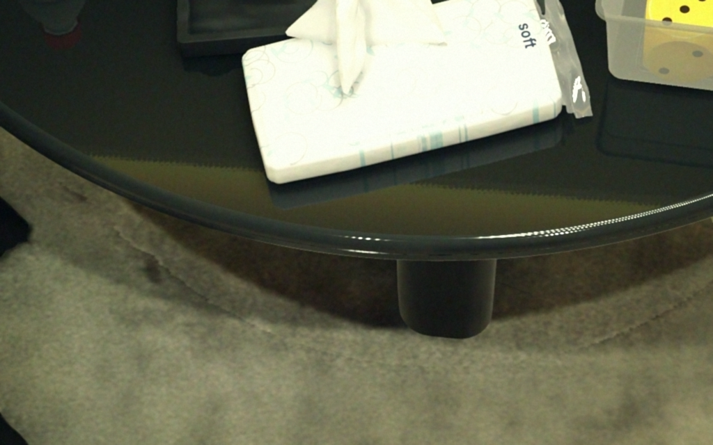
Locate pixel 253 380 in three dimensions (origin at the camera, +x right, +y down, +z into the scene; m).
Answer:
(-0.083, 0.128, 2.125)

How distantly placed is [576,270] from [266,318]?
10.12 inches

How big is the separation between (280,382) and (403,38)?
1.531 ft

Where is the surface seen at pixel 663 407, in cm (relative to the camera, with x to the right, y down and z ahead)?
(24.3, 14.7, 208.4)

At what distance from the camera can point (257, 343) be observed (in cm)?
214.4

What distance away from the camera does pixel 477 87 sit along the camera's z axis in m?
1.718

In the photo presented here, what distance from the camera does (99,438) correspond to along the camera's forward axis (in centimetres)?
210.7

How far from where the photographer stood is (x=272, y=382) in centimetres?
212.3

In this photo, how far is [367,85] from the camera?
67.88 inches

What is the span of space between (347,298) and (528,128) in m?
0.459

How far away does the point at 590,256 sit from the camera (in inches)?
85.25

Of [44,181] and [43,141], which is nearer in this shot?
[43,141]

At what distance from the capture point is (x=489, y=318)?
2.120 m

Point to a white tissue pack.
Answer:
(499, 57)

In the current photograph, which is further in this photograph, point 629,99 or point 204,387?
point 204,387

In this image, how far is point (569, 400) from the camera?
209.4 cm

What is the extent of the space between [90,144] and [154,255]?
45.0 centimetres
